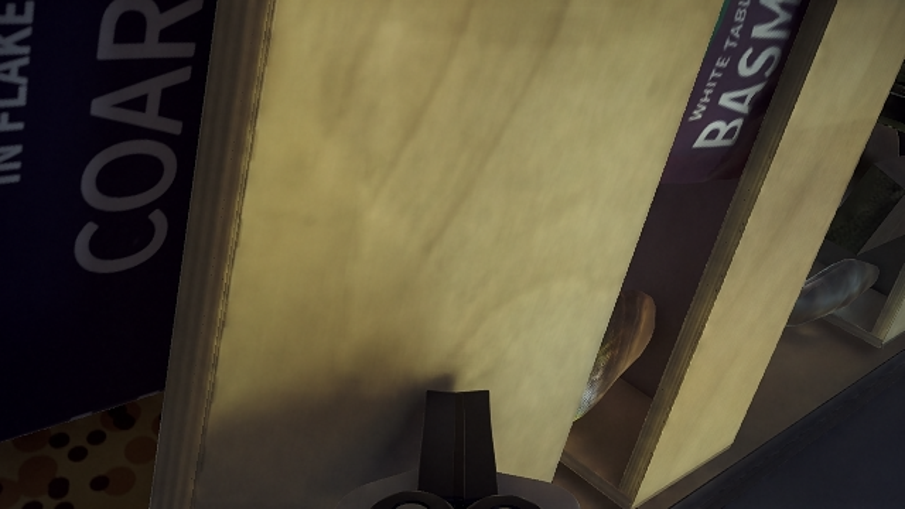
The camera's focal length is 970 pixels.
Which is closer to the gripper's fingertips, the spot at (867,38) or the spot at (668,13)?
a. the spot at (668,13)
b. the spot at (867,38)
a
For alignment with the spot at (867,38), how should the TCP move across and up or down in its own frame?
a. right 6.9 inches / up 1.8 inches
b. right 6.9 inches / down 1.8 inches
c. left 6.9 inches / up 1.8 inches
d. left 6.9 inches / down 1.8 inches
a
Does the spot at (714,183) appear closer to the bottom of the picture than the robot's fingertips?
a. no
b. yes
a
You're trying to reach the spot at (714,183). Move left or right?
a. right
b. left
a
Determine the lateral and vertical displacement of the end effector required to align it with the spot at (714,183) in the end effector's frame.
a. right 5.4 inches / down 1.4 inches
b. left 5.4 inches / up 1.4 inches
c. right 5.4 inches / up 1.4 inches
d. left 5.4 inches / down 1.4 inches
a
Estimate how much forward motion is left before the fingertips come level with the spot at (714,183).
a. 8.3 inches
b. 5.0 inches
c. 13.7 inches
c
